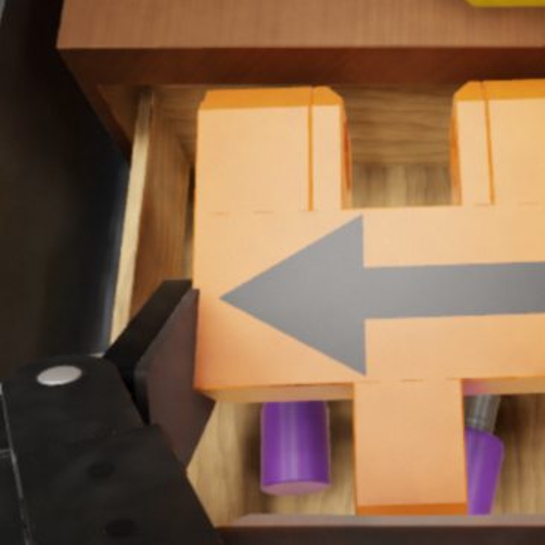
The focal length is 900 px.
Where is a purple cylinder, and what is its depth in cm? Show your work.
Pixel: (295, 468)
Opposite edges: (260, 448), (329, 448)
Span in pixels = 329 - 260 = 69 px
Real span ≈ 1.4 cm
Depth = focal length * real span / span in pixels = 900 * 1.4 / 69 = 18.3 cm
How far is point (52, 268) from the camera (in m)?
0.188
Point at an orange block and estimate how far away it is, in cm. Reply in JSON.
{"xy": [520, 303], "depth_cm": 13.4}
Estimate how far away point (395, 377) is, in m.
0.131
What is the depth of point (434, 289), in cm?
13.4
